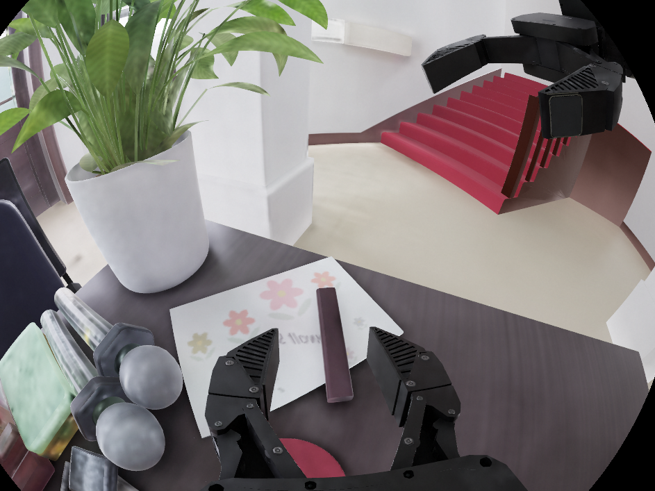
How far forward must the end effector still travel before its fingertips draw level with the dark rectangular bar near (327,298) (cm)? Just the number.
7.5

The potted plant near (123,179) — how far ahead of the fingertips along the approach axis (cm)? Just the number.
1.4

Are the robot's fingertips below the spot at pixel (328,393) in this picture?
No

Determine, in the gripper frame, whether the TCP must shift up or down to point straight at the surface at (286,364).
down

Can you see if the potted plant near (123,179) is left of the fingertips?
Yes

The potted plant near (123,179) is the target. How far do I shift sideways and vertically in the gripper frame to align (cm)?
17.0 left, 12.7 up

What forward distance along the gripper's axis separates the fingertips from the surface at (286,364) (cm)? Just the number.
3.0

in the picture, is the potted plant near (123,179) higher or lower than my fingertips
Higher

